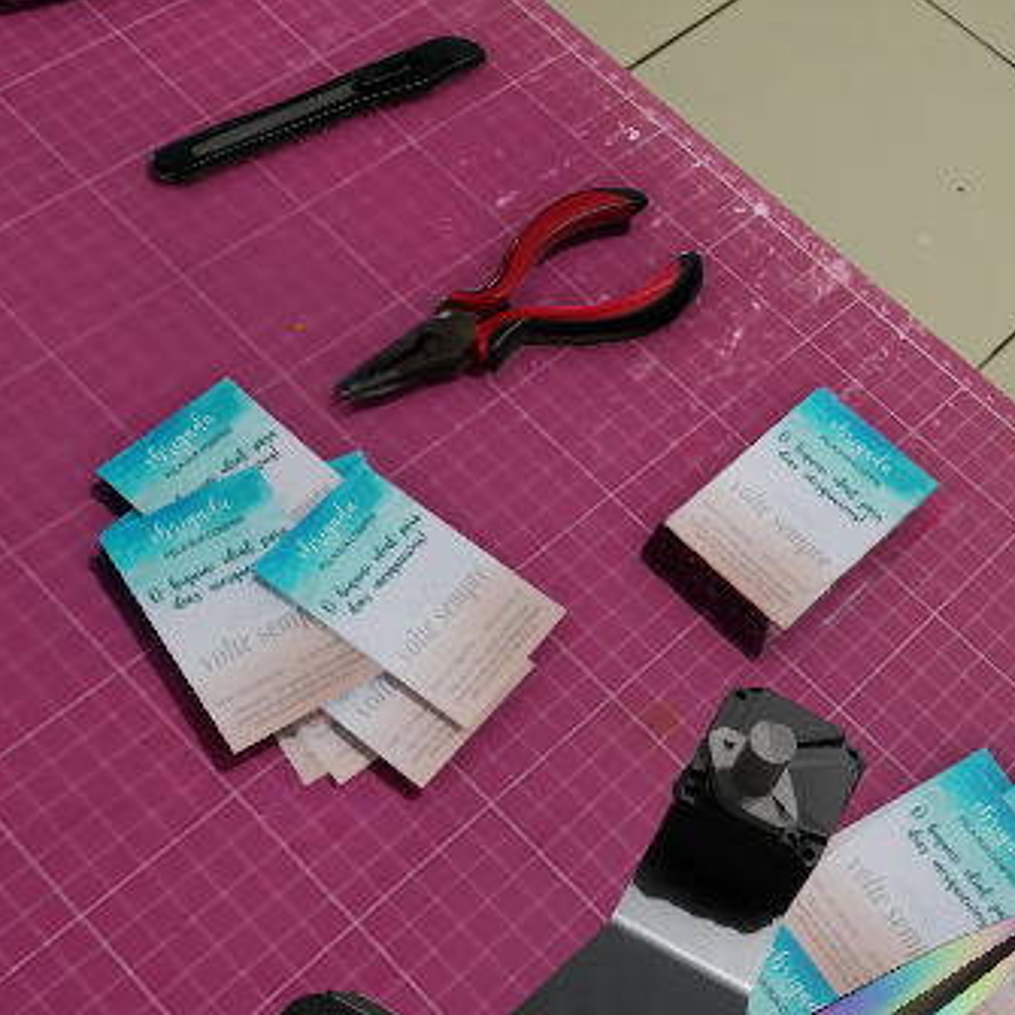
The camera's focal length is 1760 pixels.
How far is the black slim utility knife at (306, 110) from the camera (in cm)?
65.6
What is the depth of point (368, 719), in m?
0.501
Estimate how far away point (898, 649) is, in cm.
56.1
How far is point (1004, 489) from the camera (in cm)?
60.6
